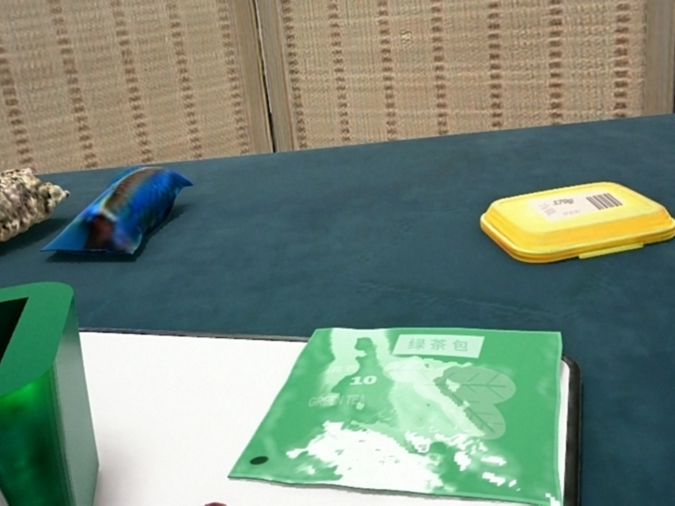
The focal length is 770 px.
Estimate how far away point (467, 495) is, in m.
0.21
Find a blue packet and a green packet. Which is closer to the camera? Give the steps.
Blue packet: at (130, 211), depth ≈ 44.9 cm
Green packet: at (455, 434), depth ≈ 23.2 cm
Comparison: 23.2 < 44.9
Answer: green packet
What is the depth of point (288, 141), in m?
0.96
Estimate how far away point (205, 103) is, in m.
0.90
